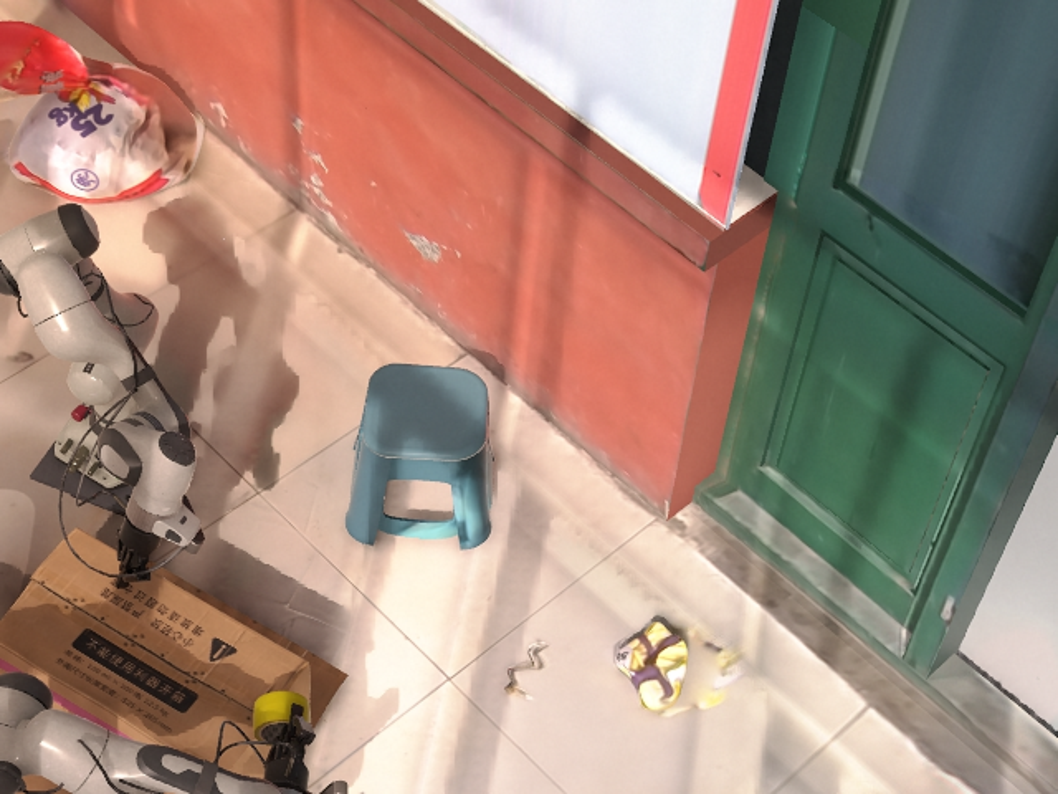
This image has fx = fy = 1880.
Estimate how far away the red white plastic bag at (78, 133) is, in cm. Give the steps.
Real size ≈ 34.2 cm
Endpoints: (53, 195), (108, 63)
Size in the image = √((108 - 53)² + (195 - 63)²) = 143 px
Depth = focal length · real size / size in the image = 1880 · 34.2 / 143 = 449.6 cm
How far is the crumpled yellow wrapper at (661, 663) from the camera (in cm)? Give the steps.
Real size ≈ 13.3 cm
Endpoints: (634, 686), (685, 645)
Size in the image = √((685 - 634)² + (686 - 645)²) = 65 px
Depth = focal length · real size / size in the image = 1880 · 13.3 / 65 = 384.7 cm
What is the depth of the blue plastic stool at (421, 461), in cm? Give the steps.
Real size ≈ 35.5 cm
Endpoints: (418, 537), (427, 365)
Size in the image = √((427 - 418)² + (537 - 365)²) = 172 px
Depth = focal length · real size / size in the image = 1880 · 35.5 / 172 = 388.0 cm
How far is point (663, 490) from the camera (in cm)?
394.9
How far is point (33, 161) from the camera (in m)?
4.39
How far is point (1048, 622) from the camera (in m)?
3.92
